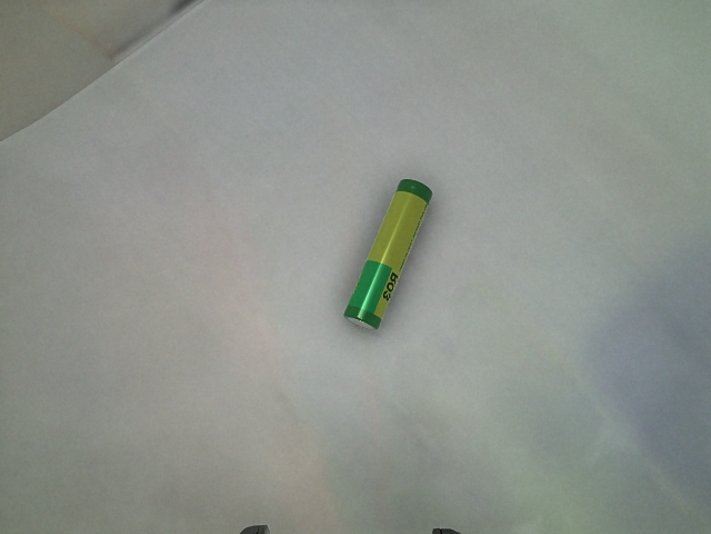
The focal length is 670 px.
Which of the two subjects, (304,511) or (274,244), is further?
(274,244)

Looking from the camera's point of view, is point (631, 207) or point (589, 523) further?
point (631, 207)

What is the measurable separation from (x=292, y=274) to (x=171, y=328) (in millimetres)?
37

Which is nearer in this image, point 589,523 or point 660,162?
point 589,523

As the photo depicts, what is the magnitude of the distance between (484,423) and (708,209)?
9.0 cm

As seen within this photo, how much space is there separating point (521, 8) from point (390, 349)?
117 mm

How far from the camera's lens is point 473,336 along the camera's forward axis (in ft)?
0.60

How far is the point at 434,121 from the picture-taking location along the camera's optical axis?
0.662 feet

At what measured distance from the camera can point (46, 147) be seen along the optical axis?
0.664 feet

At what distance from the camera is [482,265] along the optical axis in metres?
0.19

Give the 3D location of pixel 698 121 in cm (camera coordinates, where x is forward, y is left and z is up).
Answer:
(20.0, -10.2, 4.3)

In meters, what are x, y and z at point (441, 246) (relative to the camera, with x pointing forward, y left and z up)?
(0.191, -0.025, 0.006)

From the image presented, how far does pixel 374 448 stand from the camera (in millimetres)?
176

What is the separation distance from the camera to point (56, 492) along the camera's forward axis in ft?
0.57

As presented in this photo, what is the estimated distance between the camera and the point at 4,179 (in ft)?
0.66

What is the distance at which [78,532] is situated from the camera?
0.564 feet
